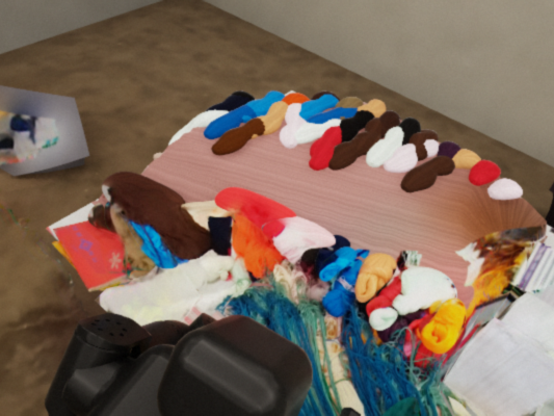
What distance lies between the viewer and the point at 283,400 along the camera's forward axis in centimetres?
42.8

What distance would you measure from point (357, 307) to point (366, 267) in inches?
4.66

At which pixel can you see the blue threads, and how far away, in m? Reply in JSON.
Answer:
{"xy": [387, 383], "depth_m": 1.059}

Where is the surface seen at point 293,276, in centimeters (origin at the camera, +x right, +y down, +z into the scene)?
(5.2, 20.9, 125.8)

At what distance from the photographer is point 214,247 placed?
1367 millimetres

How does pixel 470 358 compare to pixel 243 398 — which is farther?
pixel 470 358

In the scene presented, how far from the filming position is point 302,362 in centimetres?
49.7

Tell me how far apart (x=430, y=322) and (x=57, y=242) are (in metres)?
1.200

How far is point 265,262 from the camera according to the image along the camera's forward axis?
129.5 cm

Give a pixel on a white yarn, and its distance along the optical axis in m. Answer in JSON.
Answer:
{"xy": [216, 273], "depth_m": 1.354}

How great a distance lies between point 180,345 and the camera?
46.2 centimetres

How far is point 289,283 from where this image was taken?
4.113ft

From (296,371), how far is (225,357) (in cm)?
8.8

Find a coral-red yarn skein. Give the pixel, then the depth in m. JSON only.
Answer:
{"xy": [257, 214], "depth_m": 1.258}

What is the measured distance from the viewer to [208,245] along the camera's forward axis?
1373mm

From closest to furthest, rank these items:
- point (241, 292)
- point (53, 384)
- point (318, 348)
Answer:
point (53, 384) → point (318, 348) → point (241, 292)

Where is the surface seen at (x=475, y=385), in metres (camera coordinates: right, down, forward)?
(0.538, 0.481, 1.092)

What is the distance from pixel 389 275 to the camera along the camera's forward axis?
3.569ft

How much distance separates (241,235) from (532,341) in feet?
2.832
